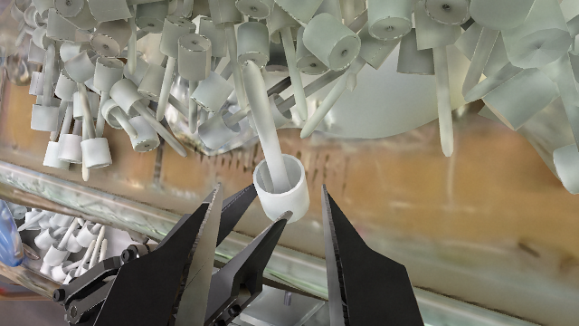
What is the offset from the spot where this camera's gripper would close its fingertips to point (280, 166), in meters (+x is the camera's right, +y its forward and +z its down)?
(0.001, 0.039, -0.006)

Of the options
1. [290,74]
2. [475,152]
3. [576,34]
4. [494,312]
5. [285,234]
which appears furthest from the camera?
[285,234]

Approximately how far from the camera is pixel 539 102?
160 millimetres

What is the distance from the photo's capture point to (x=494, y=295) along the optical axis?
0.191 m

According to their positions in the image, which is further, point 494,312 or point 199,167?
point 199,167

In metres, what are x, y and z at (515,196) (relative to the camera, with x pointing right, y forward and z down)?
(0.107, 0.191, 0.016)

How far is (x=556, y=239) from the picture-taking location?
0.182 metres

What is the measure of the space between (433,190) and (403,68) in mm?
65

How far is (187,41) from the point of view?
0.775 feet

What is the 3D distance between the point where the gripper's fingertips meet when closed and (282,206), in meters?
0.048

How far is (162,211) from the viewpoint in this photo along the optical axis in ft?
0.928

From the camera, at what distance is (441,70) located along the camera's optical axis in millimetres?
186

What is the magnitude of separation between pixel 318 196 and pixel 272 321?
91 mm

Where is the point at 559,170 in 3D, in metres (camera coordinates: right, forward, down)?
(0.106, 0.158, 0.003)

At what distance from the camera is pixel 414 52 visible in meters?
0.194

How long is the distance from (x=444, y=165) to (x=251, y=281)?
0.115 meters

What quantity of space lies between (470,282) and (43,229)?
1.730 ft

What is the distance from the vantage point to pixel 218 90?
25.0 centimetres

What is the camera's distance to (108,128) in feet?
1.115

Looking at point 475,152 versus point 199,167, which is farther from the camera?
point 199,167

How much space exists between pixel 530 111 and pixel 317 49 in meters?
0.094

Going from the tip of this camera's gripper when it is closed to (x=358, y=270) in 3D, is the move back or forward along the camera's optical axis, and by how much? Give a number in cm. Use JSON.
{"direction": "back", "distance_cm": 3.5}

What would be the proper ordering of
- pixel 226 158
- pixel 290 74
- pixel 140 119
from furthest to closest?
1. pixel 140 119
2. pixel 226 158
3. pixel 290 74

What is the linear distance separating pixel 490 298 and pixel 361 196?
80mm

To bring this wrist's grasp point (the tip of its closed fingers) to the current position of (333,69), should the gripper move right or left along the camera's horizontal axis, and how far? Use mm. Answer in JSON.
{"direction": "right", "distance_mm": 25}

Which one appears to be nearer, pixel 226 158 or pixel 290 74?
pixel 290 74

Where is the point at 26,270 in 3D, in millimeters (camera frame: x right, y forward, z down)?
(-359, 549, 146)
